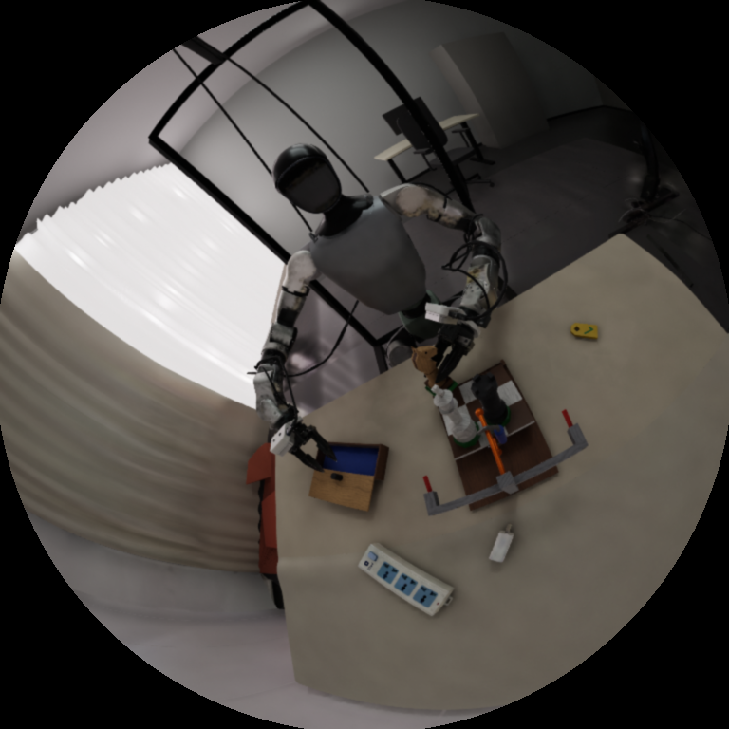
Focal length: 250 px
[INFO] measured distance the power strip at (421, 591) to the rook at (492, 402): 329 mm
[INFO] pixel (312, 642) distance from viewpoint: 324 mm
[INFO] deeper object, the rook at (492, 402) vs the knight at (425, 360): The knight
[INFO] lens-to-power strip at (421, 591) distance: 289 mm
